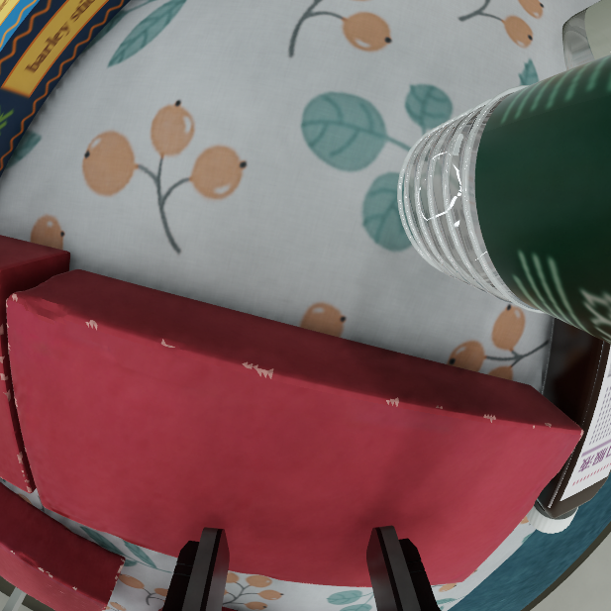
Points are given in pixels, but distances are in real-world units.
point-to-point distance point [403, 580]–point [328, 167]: 14.5 centimeters
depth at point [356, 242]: 13.2 centimeters
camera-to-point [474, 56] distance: 11.1 centimeters
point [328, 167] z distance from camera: 12.4 centimeters
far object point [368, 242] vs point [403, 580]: point [368, 242]
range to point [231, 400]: 9.4 centimeters
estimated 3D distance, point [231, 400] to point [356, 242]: 7.8 centimeters
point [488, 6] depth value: 10.2 centimeters
